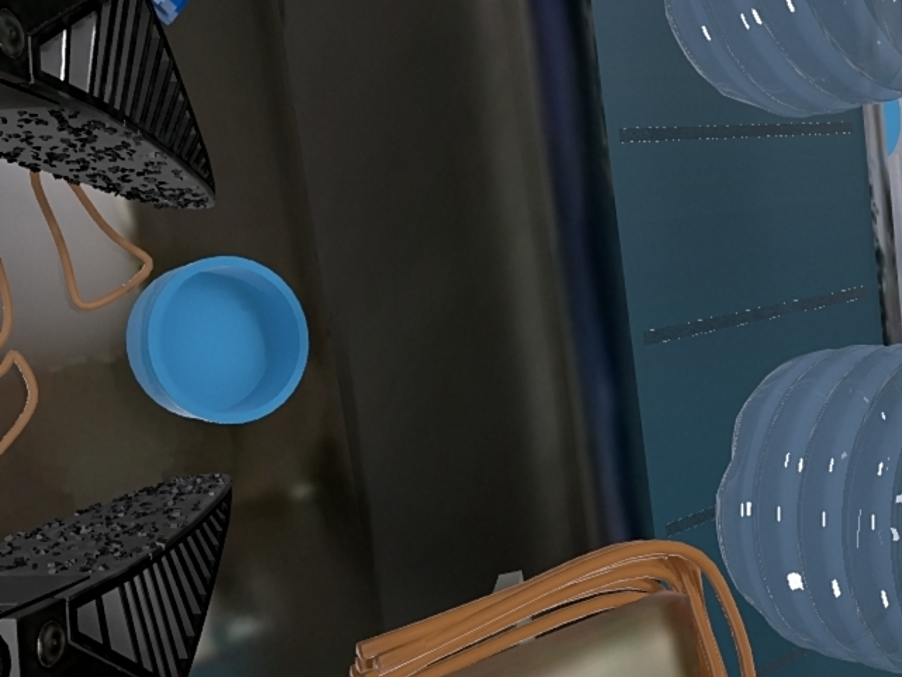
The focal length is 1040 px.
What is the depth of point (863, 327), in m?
0.244
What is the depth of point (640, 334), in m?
0.197
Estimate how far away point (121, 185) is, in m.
0.175
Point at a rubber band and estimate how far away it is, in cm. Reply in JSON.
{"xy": [30, 383], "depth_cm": 19.7}
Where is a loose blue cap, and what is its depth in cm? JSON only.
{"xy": [192, 348], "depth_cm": 21.7}
